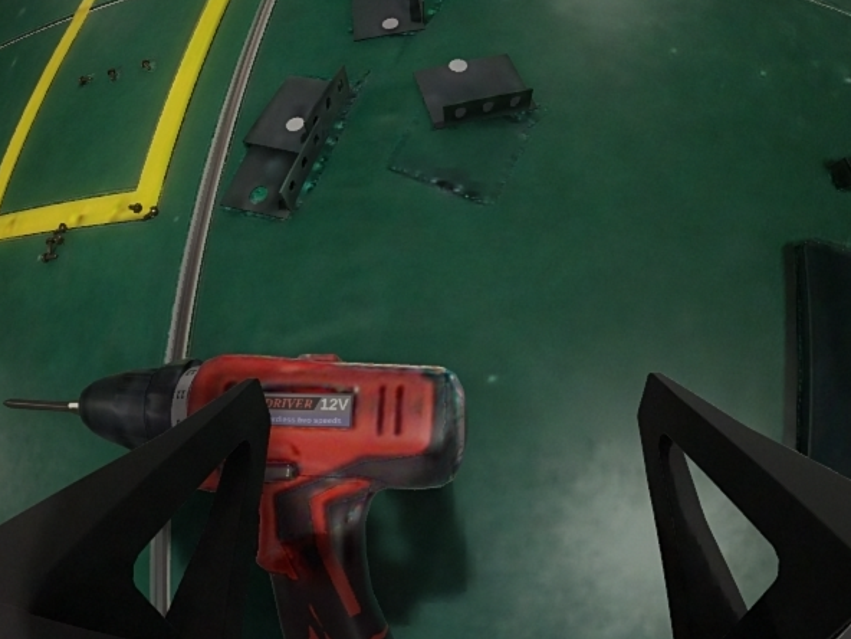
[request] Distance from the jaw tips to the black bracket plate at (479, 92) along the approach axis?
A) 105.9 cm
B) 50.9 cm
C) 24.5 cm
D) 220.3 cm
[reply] C
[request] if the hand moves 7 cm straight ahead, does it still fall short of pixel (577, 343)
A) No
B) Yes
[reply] B
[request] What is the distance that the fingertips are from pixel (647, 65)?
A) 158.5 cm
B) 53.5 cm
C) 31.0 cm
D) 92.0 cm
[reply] C
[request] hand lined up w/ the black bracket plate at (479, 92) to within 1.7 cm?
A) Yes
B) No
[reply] B
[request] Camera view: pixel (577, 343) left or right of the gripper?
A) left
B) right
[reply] B
